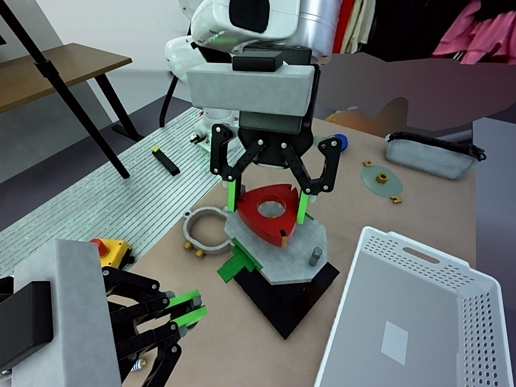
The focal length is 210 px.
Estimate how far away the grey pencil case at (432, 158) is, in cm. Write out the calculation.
True size ~ 9.6 cm
Endpoints: (430, 173), (437, 139)
Apparent size = sqrt((437 - 430)**2 + (173 - 139)**2) = 35 px
Distance from the camera = focal length * true size / apparent size = 210 * 9.6 / 35 = 57.6 cm
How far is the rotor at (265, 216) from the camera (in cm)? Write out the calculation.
True size ~ 7.2 cm
Endpoints: (239, 216), (296, 216)
Apparent size = 296 - 239 = 57 px
Distance from the camera = focal length * true size / apparent size = 210 * 7.2 / 57 = 26.5 cm
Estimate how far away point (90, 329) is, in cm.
9.1
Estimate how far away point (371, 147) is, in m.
0.68
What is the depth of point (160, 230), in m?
0.65
